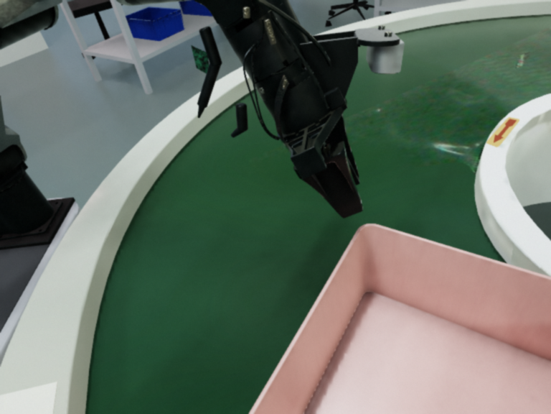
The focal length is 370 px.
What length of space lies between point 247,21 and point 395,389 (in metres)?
0.344

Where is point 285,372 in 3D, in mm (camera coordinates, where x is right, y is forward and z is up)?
(7, 274, -122)

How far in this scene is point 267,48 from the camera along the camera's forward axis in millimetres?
281

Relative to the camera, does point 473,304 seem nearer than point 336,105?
No

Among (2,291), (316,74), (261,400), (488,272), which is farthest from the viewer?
(2,291)

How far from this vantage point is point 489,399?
31.9cm

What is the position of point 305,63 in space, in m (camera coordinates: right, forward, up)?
(0.023, 0.282, 0.109)

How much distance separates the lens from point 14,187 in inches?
22.48

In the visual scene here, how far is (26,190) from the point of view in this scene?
58.8 cm

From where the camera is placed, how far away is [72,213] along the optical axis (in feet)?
2.166

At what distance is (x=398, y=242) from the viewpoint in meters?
0.352

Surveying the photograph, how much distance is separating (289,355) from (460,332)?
0.642ft

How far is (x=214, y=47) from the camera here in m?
0.303

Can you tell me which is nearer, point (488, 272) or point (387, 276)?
point (488, 272)

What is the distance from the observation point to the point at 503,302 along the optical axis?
1.071 feet

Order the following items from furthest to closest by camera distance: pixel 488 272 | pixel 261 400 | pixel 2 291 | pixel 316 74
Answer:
1. pixel 2 291
2. pixel 488 272
3. pixel 316 74
4. pixel 261 400

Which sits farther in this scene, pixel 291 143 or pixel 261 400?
pixel 291 143

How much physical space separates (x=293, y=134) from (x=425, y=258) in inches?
6.65

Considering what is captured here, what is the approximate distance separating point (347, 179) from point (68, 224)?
21.02 inches

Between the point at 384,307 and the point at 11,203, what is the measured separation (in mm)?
569

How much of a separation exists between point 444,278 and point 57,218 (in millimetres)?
610

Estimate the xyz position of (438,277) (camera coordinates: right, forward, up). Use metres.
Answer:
(0.154, 0.350, -0.067)

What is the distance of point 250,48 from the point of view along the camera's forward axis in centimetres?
27.9
